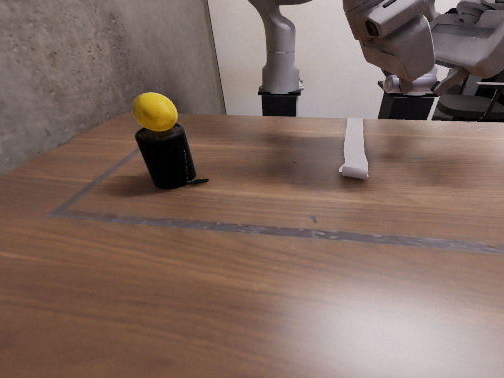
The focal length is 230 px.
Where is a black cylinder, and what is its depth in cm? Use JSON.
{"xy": [169, 162], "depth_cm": 39.5}
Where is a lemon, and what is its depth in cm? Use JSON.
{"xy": [162, 113], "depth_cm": 35.3}
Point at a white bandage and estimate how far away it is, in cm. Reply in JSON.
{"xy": [354, 141], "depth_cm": 56.4}
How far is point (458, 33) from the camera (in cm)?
39.0
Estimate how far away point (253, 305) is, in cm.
25.0
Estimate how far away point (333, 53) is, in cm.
128.3
